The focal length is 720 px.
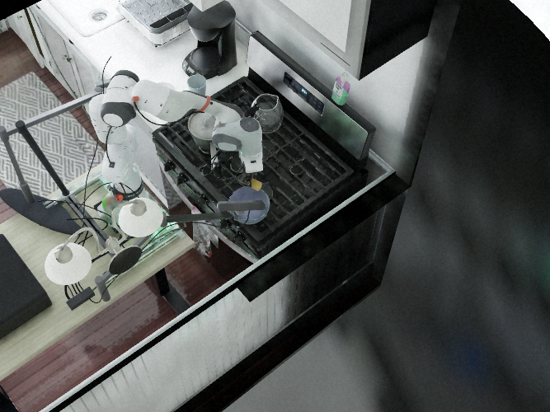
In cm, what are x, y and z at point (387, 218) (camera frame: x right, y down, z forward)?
(53.4, 6.0, 340.0)

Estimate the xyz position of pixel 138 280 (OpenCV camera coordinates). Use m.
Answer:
(-0.554, 0.302, 2.889)

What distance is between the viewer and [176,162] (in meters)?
3.15

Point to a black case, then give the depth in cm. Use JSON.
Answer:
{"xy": [1, 278], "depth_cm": 276.3}

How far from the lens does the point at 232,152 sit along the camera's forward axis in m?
2.67

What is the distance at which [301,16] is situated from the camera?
2423 millimetres

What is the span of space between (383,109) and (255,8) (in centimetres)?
83.4

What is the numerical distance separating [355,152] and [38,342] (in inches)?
58.36

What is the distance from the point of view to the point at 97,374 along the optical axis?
8.437ft

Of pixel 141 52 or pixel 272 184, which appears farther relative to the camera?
pixel 141 52

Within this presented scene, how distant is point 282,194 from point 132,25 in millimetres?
1272

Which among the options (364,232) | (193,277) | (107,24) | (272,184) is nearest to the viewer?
(272,184)

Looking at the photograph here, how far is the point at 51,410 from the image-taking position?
8.205ft

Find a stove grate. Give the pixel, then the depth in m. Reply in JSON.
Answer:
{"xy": [246, 227], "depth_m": 2.930}

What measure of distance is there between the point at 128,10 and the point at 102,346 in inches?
68.03

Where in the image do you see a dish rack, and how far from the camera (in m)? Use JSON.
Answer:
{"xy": [168, 23], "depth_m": 3.430}

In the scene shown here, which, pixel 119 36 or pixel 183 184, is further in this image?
pixel 119 36

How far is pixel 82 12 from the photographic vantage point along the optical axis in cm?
396.3

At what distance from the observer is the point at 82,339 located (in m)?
3.65

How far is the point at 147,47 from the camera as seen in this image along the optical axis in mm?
3549
